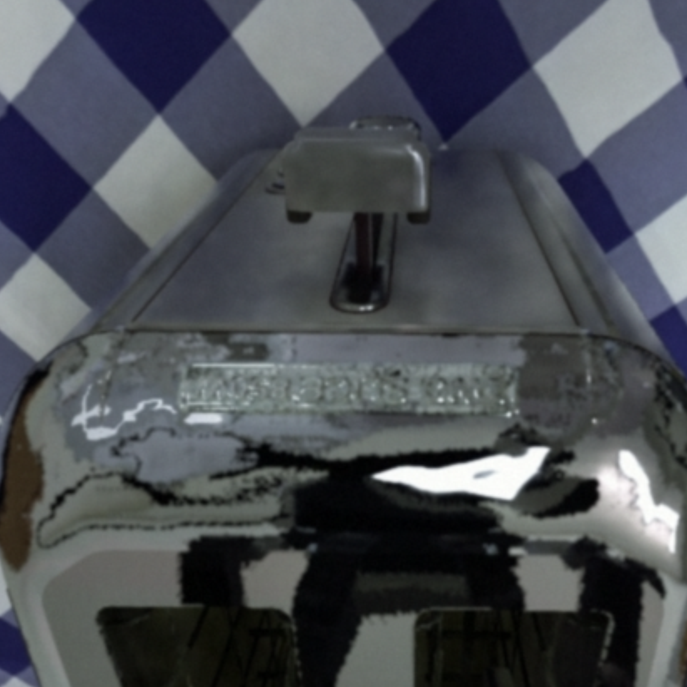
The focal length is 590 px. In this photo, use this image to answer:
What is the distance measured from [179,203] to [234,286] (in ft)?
0.53

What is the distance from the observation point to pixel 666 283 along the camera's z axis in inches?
10.10

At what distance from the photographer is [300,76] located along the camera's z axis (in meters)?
0.25

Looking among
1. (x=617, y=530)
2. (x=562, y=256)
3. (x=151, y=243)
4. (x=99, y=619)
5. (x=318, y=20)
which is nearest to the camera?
(x=617, y=530)

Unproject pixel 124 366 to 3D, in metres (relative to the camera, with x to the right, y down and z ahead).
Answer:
(-0.036, 0.005, 0.104)

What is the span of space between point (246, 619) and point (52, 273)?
182 millimetres

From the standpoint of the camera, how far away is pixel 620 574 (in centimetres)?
9.2

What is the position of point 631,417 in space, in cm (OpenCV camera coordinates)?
(4.7, 1.2, 9.1)

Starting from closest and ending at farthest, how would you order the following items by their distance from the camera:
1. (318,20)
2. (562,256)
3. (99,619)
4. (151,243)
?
(99,619)
(562,256)
(318,20)
(151,243)

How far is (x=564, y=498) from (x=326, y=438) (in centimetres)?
4.0

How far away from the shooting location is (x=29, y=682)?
0.42 metres

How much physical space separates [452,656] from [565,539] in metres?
0.19

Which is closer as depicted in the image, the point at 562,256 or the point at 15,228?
the point at 562,256

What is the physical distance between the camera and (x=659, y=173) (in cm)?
24.0

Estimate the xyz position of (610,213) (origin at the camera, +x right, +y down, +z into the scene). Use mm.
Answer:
(116, -56, 249)

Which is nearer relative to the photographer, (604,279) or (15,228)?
(604,279)

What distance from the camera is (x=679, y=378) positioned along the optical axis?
99 millimetres

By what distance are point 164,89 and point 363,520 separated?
217mm

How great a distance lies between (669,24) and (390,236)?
16.5cm

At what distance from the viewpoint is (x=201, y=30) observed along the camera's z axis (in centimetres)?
24.5

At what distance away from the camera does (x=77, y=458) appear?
0.328 ft

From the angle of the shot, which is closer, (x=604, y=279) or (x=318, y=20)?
(x=604, y=279)

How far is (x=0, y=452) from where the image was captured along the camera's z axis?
0.360 feet
